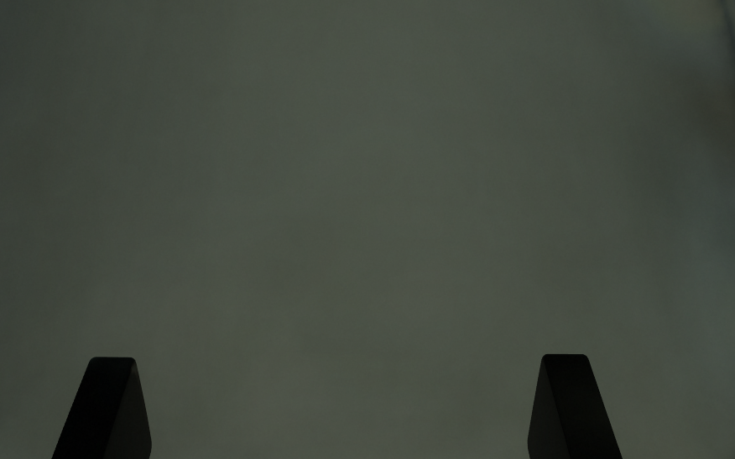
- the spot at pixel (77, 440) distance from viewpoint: 12 centimeters
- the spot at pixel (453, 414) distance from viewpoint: 23 centimeters
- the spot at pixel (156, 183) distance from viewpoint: 25 centimeters
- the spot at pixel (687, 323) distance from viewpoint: 24 centimeters
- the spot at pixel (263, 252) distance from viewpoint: 24 centimeters
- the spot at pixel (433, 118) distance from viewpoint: 26 centimeters
